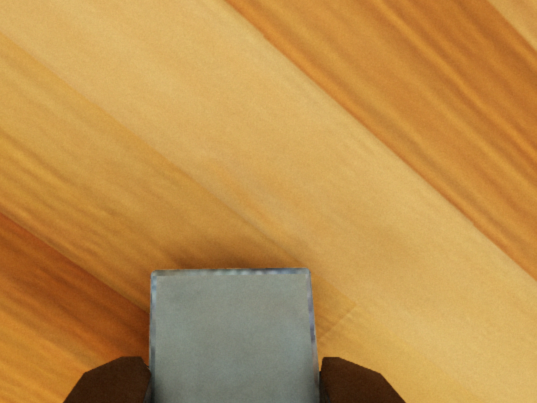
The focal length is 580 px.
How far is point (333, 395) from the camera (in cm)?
9.1
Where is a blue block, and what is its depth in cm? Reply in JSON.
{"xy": [226, 335], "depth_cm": 10.0}
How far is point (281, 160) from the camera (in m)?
0.114
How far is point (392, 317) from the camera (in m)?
0.128
